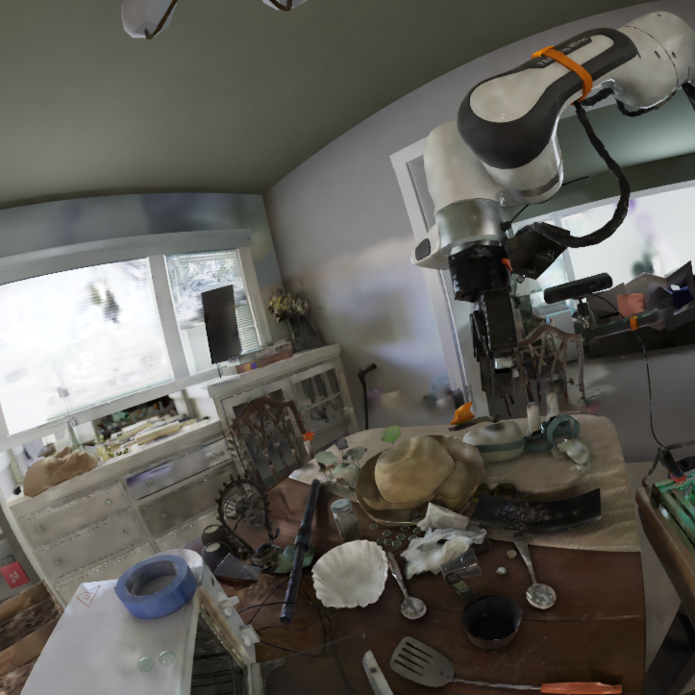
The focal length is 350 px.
From the camera's point of view, is point 518,121 more than 10 centimetres away? (yes/no)
Answer:
yes
Estimate the depth separation of the drawer @ 173,474 relative to the wide-brimmed hat @ 406,480.
Answer:
94.3 centimetres
Calculate the distance from the chair @ 541,331 to the white fluted dish @ 343,573.
Answer:
159.9 centimetres
What's the depth of the black cup @ 484,621 in this frame?
Answer:
36.5 centimetres
Estimate the distance from the camera to the white fluted dish @ 343,573.
Answer:
54.9 centimetres
Estimate depth: the chair @ 541,331.
Answer:
164.8 centimetres
Which one is more distant from the lens: the blue tape roll @ 142,604 or point 289,473?
Answer:
point 289,473
